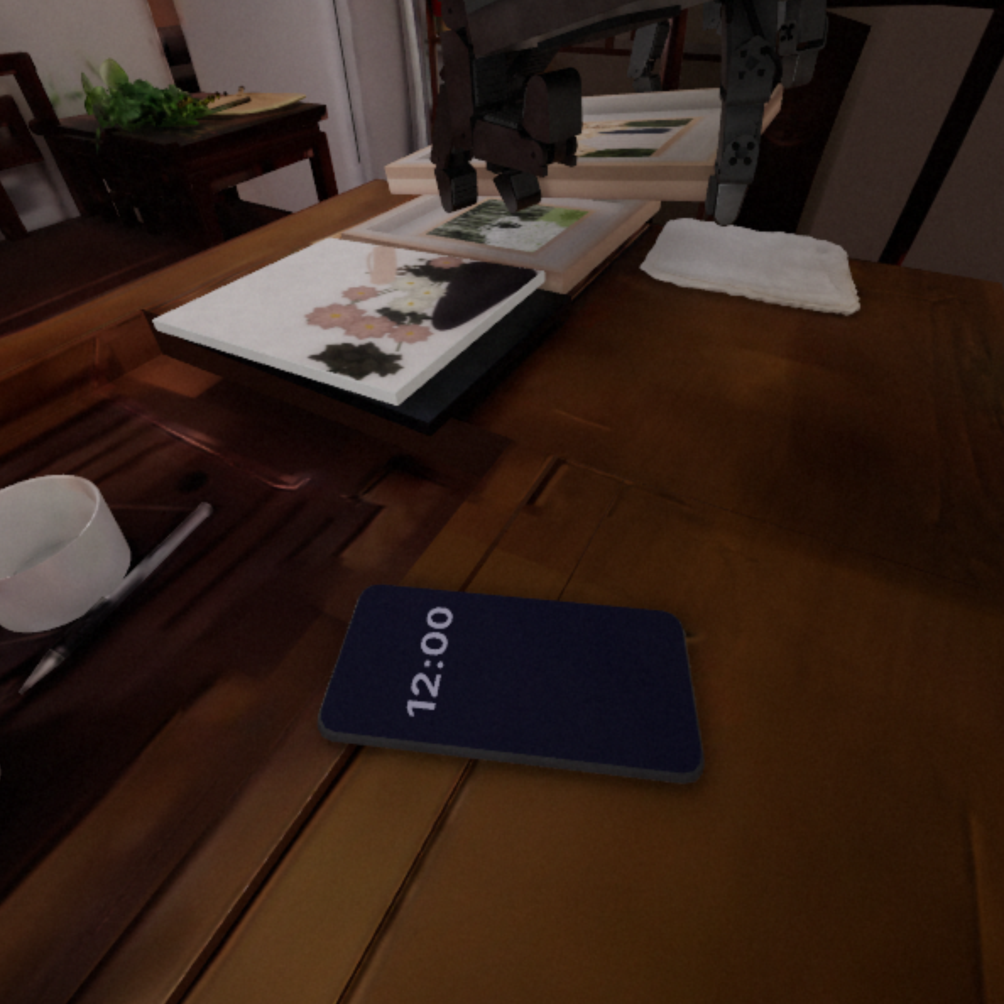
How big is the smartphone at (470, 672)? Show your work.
Physical size ≈ 15.1 cm
Endpoints: (338, 657), (694, 699)
Size in pixels = sqrt((694 - 338)^2 + (699 - 657)^2) = 358 px
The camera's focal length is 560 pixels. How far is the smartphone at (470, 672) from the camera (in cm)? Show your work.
Depth = focal length * physical size / size in pixels = 560 * 15.1 / 358 = 23.6 cm
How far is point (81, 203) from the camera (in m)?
1.35
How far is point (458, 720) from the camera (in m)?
0.22
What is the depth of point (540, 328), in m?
0.44
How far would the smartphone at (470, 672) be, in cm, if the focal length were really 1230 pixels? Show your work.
Depth = focal length * physical size / size in pixels = 1230 * 15.1 / 358 = 51.9 cm
